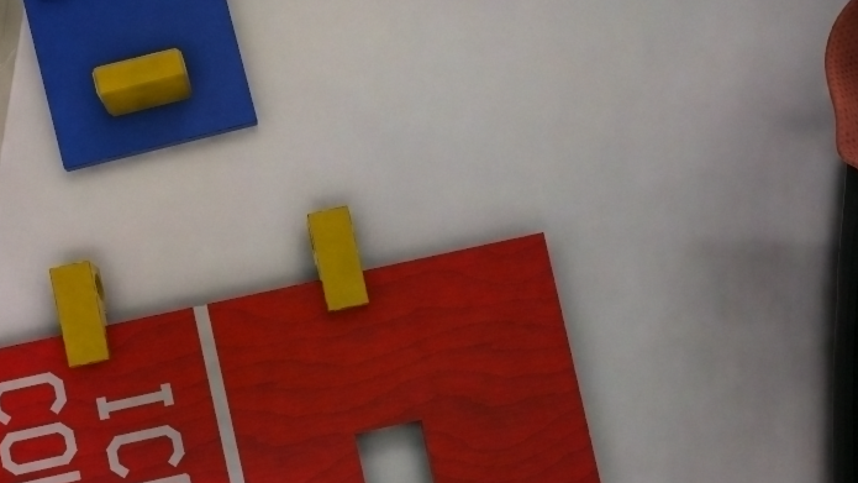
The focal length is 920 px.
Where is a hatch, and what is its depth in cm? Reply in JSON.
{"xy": [112, 45], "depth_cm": 27.9}
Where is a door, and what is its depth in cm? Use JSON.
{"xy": [233, 400], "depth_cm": 26.6}
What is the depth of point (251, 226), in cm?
28.0
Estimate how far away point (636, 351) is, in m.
0.279
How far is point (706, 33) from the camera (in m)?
0.286
